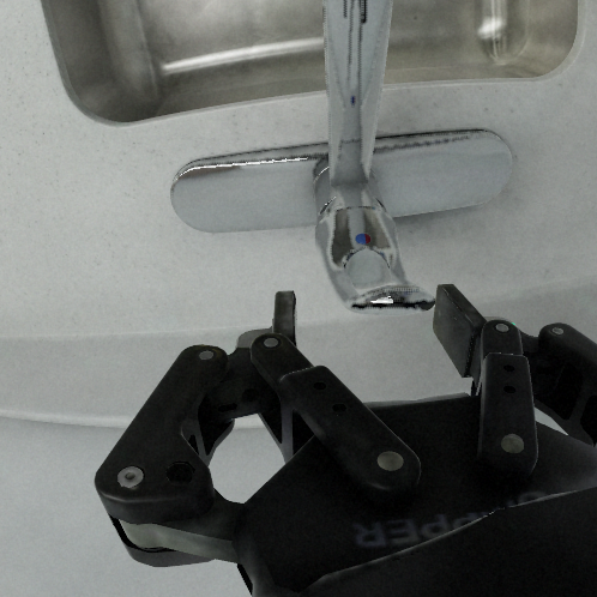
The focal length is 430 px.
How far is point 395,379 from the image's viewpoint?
32.7 centimetres

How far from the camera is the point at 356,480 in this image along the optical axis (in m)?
0.075

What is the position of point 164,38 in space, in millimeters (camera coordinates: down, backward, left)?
(-250, -345, 132)

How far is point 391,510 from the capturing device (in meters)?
0.071

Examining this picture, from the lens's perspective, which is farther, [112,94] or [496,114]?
[112,94]

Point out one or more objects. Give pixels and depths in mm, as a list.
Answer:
- faucet lever handle (368, 237): 204 mm
- faucet base plate (273, 182): 278 mm

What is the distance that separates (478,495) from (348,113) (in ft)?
0.517

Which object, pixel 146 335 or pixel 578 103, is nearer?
pixel 578 103

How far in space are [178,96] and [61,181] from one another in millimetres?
137

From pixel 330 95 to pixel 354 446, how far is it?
0.143 m

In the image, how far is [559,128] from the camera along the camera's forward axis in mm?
264

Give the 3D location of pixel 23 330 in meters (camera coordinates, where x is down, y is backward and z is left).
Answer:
(0.045, -0.406, 0.304)

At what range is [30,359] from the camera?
38.6cm

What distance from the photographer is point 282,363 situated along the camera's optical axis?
11.2 centimetres

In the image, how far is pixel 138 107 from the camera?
1.084ft

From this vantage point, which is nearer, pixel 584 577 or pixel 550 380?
pixel 584 577

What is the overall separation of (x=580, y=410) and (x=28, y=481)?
38.5 centimetres

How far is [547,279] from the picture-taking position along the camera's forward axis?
1.195 feet
